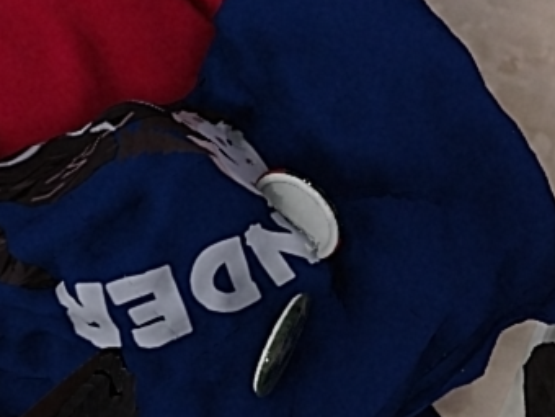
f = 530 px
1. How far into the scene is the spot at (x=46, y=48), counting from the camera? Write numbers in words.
two hundred twenty-two millimetres
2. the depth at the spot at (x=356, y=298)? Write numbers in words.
two hundred thirty-five millimetres
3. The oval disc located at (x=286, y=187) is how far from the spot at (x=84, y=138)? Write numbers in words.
eighty-one millimetres
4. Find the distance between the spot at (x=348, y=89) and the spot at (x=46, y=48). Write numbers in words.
one hundred twenty-two millimetres
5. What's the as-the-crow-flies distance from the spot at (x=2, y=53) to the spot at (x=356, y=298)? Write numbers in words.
one hundred seventy-one millimetres
